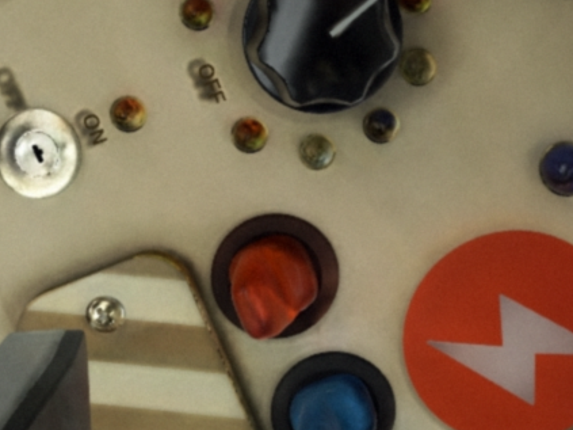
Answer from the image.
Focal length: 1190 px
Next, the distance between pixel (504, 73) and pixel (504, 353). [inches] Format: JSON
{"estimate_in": 2}

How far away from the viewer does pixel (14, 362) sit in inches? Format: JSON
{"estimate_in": 4}

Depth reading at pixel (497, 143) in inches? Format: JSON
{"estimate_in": 8}

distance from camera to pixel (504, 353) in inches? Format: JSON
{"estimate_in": 9}

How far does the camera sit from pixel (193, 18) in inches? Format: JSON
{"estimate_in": 8}

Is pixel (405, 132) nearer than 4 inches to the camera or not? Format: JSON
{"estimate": false}

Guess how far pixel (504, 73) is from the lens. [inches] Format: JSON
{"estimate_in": 8}

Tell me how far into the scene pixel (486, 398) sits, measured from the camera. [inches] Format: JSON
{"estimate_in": 9}

